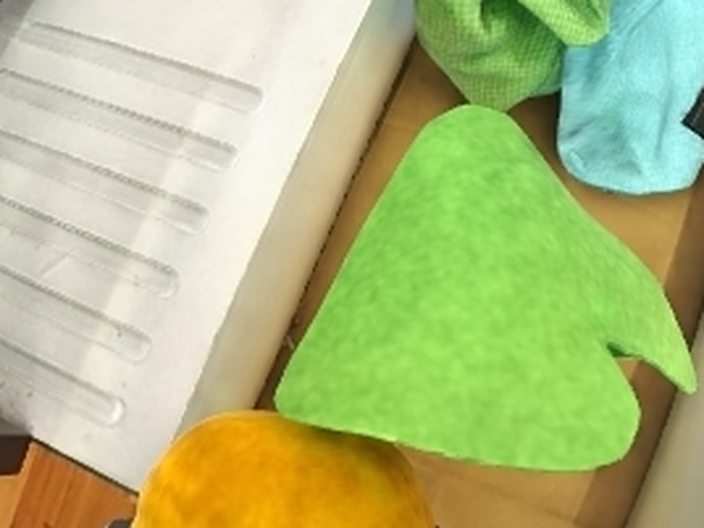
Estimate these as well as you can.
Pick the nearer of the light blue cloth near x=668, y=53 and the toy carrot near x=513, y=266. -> the toy carrot
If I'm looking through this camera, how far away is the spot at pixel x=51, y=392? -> approx. 17.3 centimetres
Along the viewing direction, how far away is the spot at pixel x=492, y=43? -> approx. 20.5 centimetres
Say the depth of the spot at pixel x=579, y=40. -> approx. 19.7 centimetres
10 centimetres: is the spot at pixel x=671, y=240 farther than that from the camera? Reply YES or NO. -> YES
